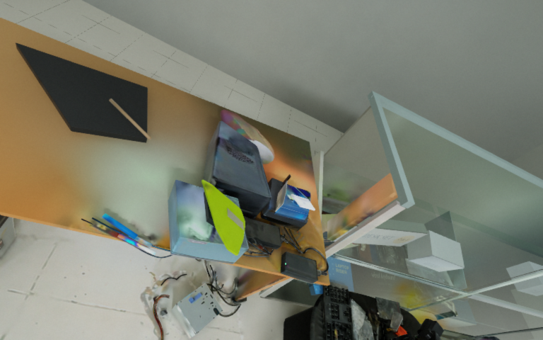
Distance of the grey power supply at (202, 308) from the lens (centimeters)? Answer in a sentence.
The grey power supply at (202, 308) appears at a camera distance of 122.6 centimetres.
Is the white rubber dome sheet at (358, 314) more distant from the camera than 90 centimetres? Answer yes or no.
yes
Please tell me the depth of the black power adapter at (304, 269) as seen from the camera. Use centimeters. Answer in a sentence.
The black power adapter at (304, 269) is at a depth of 80.0 centimetres.
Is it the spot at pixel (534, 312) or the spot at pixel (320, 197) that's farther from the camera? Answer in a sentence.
Seen from the camera, of the spot at pixel (534, 312) and the spot at pixel (320, 197) the further one is the spot at pixel (534, 312).
